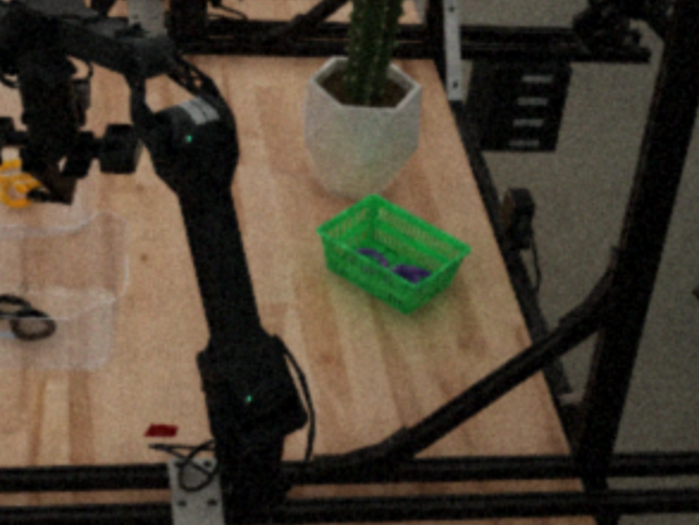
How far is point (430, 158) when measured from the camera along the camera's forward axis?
92.21 inches

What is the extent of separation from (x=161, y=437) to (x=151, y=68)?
0.42 metres

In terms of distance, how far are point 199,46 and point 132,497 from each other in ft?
2.93

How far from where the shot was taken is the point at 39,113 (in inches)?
72.18

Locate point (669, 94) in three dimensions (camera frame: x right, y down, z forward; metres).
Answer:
(0.293, -0.154, 1.587)

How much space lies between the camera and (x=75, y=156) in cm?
188.6

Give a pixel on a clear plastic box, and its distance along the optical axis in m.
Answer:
[77, 289], 2.029 m

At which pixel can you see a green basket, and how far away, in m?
(335, 249), 2.081 m

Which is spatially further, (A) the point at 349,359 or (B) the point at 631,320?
(A) the point at 349,359

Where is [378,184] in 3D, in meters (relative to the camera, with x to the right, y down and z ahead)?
(0.037, -0.100, 2.226)

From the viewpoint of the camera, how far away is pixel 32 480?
5.757ft

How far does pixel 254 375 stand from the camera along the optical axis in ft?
5.56

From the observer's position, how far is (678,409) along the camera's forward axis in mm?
3313

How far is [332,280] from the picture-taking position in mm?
2103

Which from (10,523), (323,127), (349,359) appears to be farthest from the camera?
(323,127)

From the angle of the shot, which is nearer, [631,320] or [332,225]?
[631,320]

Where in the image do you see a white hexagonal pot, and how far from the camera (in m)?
(363, 161), 2.169 m

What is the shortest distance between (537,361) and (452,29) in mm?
843

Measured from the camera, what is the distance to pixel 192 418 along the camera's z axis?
1880mm

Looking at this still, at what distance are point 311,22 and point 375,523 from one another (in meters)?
0.94
